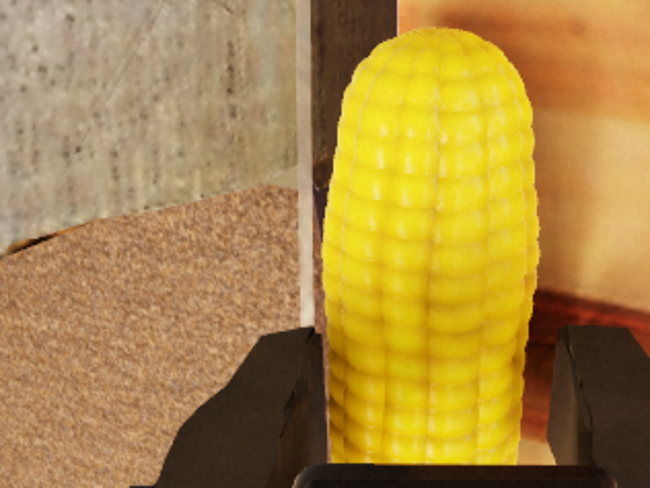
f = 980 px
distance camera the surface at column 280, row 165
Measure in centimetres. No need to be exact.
20cm
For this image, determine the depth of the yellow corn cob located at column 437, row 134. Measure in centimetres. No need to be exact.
13cm
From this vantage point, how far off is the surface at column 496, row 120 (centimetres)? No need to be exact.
13cm
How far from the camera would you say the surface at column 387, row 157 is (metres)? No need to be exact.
0.13m
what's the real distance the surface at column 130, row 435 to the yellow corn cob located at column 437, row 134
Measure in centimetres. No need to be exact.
98cm
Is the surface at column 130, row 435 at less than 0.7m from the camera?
no
